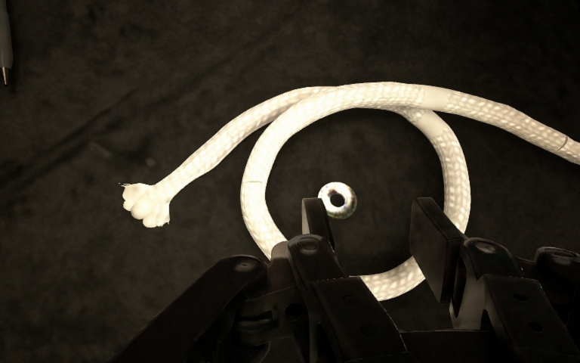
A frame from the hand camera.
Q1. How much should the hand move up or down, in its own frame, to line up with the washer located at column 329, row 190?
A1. 1.4 cm down.

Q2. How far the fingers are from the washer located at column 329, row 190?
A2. 8.3 cm.

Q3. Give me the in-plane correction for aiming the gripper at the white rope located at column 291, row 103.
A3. 2.6 cm left, 3.2 cm up.

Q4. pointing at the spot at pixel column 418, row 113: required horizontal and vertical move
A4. 4.9 cm right, 2.6 cm up.

